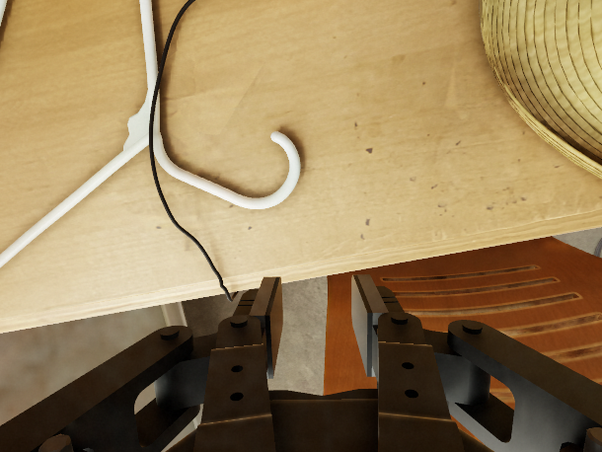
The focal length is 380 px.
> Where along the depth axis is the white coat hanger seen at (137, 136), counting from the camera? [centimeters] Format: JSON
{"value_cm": 26.6}
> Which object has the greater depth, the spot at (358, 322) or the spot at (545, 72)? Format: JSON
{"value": "spot at (545, 72)"}
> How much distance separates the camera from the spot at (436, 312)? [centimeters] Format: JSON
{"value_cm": 44.3}
